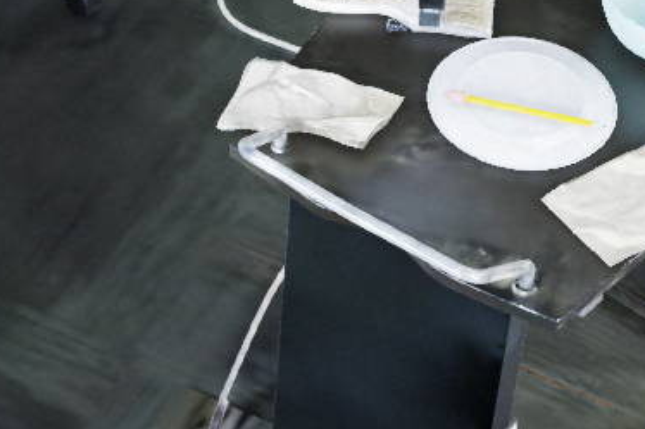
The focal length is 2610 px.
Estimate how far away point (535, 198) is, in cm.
252.5
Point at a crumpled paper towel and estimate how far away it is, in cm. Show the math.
Position in the image: (309, 102)
Edges: (236, 92), (392, 114)
Size in pixels = √((392 − 236)² + (114 − 92)²) = 158 px
True size ≈ 16.0 cm
Depth = focal length × true size / size in pixels = 2610 × 16.0 / 158 = 264.3 cm
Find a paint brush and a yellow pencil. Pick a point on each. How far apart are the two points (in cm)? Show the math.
Paint brush: at (473, 21), depth ≈ 268.1 cm
Yellow pencil: at (464, 97), depth ≈ 258.5 cm
Difference in the image plane ≈ 8.1 cm
Depth difference = 268.1 − 258.5 = 9.6 cm
Total distance = √(difference in the image plane² + depth difference²) = √(8.1² + 9.6²) = 12.6 cm
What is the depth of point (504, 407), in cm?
262.8
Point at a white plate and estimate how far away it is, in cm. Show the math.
Position in the image: (571, 85)
Edges: (428, 103), (615, 103)
Size in pixels = 615 − 428 = 187 px
True size ≈ 18.9 cm
Depth = focal length × true size / size in pixels = 2610 × 18.9 / 187 = 263.8 cm
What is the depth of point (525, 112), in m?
2.581
